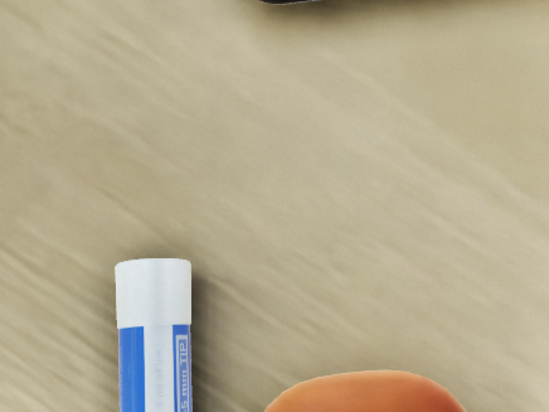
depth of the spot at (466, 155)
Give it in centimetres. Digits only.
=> 19.1
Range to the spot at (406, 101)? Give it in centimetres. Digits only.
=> 19.6
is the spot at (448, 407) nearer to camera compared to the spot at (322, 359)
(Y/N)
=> Y.
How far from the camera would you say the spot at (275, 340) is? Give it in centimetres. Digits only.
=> 18.7
